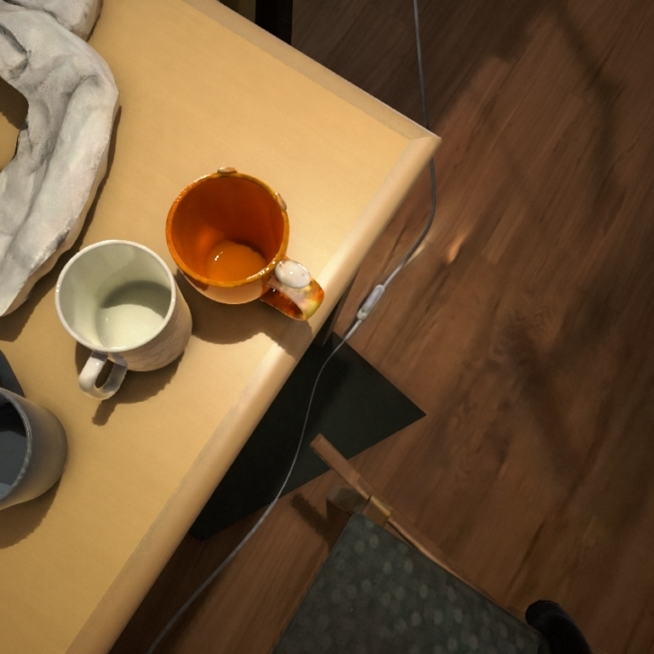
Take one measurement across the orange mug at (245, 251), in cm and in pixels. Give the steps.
Actual size ~ 7.9 cm
Edges: (184, 277), (289, 233)
Size in the image = sqrt((289 - 184)**2 + (277 - 233)**2) = 114 px
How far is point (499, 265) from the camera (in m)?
1.365
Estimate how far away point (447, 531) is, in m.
1.223
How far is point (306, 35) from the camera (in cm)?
145.7
